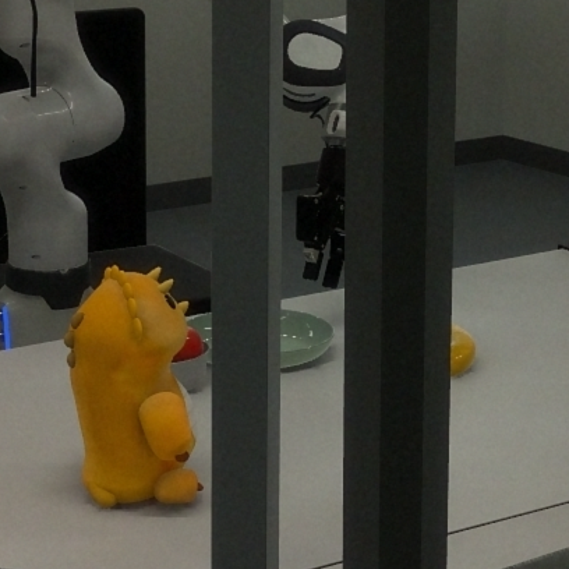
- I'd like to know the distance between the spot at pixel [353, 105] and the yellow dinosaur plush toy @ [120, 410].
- 113cm
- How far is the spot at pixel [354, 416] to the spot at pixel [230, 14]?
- 24cm
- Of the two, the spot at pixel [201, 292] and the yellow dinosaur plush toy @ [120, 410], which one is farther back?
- the spot at pixel [201, 292]
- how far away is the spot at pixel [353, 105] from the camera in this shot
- 126cm
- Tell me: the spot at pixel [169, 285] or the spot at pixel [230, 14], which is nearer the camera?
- the spot at pixel [230, 14]
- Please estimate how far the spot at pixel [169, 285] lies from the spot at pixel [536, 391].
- 59cm
